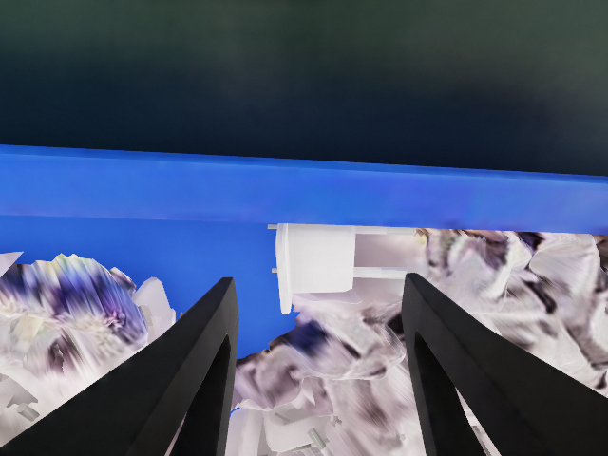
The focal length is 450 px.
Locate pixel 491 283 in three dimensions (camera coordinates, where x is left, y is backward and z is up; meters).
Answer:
(-0.064, -0.153, -0.019)

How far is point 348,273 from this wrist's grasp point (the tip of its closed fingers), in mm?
27

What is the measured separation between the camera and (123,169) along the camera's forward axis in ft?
0.35

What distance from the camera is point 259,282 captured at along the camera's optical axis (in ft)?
0.59

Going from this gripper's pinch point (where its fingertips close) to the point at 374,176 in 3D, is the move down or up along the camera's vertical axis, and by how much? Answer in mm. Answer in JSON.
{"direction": "up", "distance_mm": 30}

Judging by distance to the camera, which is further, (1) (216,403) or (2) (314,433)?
(2) (314,433)

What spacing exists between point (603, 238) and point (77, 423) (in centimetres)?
17.8

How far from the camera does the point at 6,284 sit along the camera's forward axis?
0.473ft

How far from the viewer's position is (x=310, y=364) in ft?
0.60

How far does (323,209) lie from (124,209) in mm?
51

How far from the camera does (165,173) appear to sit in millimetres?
108

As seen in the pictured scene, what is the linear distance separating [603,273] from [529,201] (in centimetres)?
6.5

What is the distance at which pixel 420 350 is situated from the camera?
0.10m

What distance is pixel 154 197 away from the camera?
0.11m

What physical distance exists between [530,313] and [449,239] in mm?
42

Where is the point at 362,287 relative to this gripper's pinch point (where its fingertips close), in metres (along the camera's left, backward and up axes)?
(-0.018, -0.049, -0.005)

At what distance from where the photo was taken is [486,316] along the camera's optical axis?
0.17m

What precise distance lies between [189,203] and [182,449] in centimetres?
5.7

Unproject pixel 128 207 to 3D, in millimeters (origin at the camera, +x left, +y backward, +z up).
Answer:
(44, -113, 5)

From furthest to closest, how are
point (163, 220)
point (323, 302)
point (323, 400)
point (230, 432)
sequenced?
point (230, 432), point (323, 400), point (323, 302), point (163, 220)

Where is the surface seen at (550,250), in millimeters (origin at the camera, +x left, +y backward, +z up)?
(-95, -172, -9)

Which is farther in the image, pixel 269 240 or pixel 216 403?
pixel 269 240

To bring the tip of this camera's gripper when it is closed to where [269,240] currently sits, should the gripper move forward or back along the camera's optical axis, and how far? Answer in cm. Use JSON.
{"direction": "forward", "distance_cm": 4.8}

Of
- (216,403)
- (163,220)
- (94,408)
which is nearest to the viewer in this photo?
(94,408)

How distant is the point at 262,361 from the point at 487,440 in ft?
0.32

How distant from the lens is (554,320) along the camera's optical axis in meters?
0.16

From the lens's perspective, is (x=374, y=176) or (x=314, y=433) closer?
(x=374, y=176)
